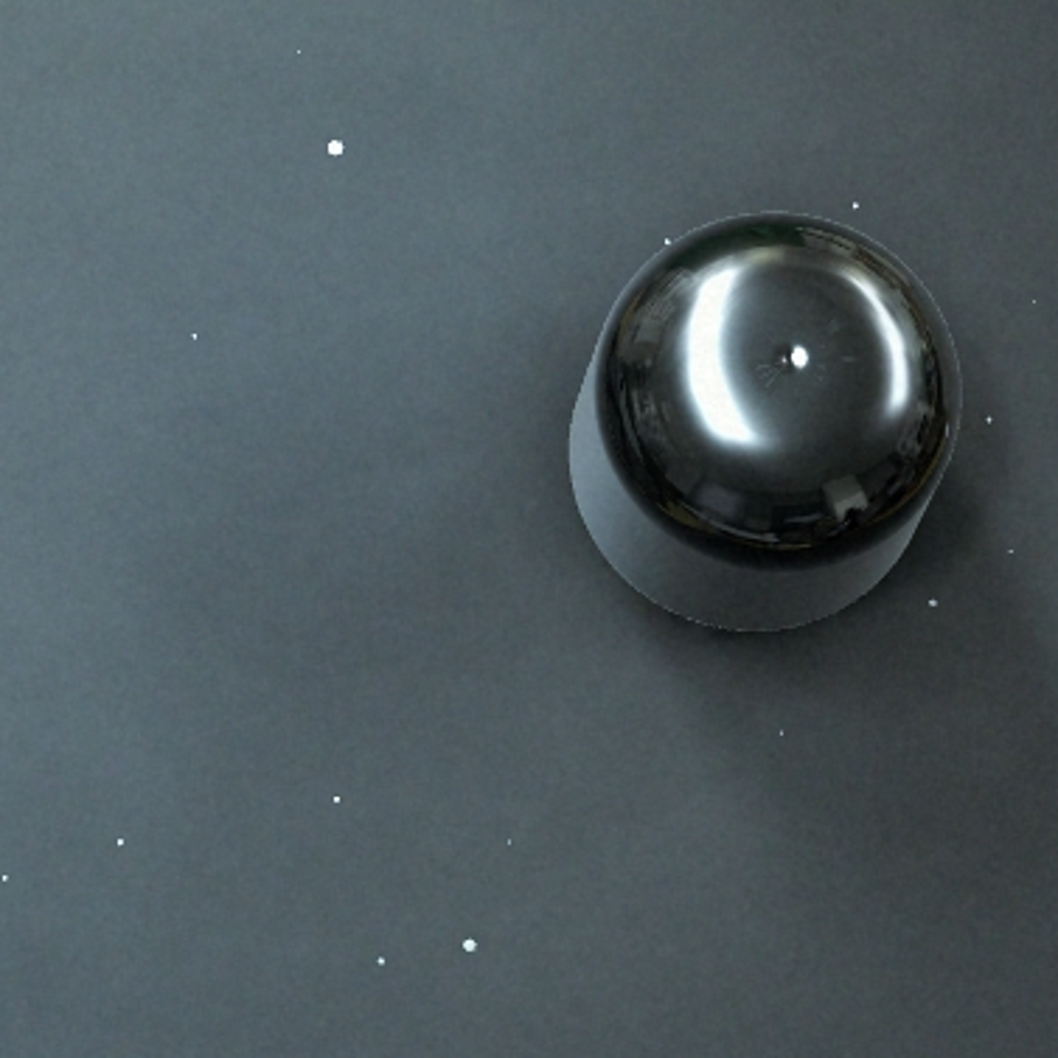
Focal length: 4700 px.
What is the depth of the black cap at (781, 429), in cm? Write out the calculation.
True span ~ 5.1 cm
Endpoints: (597, 338), (928, 503)
Span in the image = sqrt((928 - 597)**2 + (503 - 338)**2) = 370 px
Distance = focal length * true span / span in the image = 4700 * 5.1 / 370 = 64.8 cm
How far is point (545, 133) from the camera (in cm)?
70.3
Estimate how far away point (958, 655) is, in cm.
68.3
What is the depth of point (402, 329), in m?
0.69
